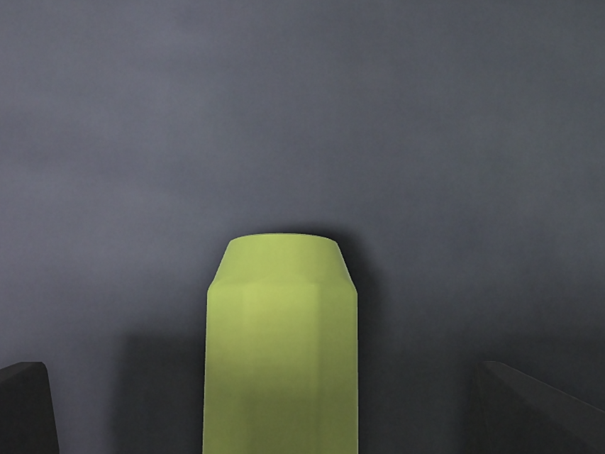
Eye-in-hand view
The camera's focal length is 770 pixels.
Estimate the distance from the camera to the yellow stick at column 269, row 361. around 8.6 cm
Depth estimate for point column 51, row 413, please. around 8.8 cm
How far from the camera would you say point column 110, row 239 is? around 10.8 cm
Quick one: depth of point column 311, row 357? around 8.6 cm
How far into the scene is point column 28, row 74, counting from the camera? around 11.0 cm
